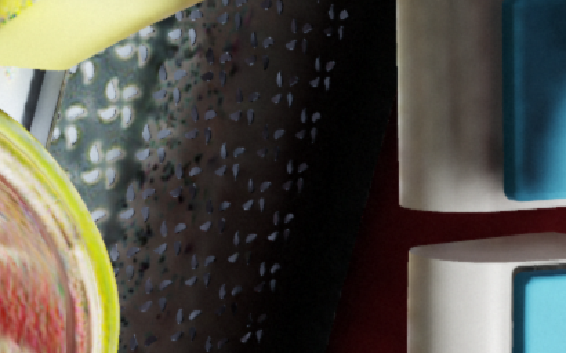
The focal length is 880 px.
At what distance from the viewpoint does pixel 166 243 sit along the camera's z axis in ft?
1.45

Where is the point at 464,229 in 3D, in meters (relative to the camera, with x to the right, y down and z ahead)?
(0.097, 0.028, 0.480)

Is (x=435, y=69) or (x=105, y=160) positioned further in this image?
(x=105, y=160)

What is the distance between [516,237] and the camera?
11.7cm

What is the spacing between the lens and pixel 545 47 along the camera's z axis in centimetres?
9.4

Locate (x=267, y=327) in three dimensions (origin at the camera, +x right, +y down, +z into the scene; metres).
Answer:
(-0.009, 0.087, 0.508)

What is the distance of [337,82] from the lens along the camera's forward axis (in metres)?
0.50

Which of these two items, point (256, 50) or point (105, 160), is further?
point (256, 50)

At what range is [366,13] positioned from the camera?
1.668 ft

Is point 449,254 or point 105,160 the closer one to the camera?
point 449,254

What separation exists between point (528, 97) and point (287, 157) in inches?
15.58

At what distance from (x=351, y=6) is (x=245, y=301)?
17.6 centimetres

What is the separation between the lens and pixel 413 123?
98mm

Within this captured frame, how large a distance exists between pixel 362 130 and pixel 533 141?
41.2cm

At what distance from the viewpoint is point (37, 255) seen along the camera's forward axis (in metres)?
0.26

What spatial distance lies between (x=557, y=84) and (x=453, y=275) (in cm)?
2.3

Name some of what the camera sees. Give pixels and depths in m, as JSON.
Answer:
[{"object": "dark rack", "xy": [370, 46], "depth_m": 0.510}]

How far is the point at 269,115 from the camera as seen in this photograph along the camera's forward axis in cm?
47.2
